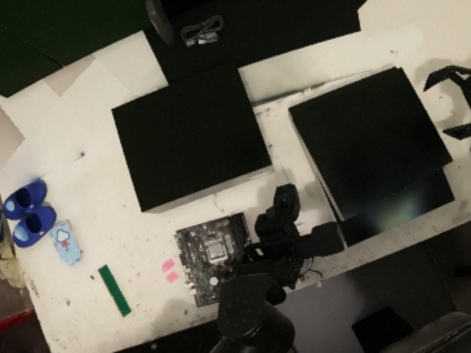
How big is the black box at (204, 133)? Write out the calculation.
Actual span ≈ 29.0 cm
Endpoints: (126, 162), (255, 115)
Span in the image = √((255 - 126)² + (162 - 115)²) = 137 px
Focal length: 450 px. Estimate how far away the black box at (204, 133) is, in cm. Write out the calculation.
Distance from the camera = focal length × actual span / span in the image = 450 × 29.0 / 137 = 95.3 cm
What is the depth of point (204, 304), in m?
1.023
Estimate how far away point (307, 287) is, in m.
1.463
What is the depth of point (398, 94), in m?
0.887
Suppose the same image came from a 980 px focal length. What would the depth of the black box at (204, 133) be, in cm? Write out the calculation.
Distance from the camera = focal length × actual span / span in the image = 980 × 29.0 / 137 = 207.4 cm
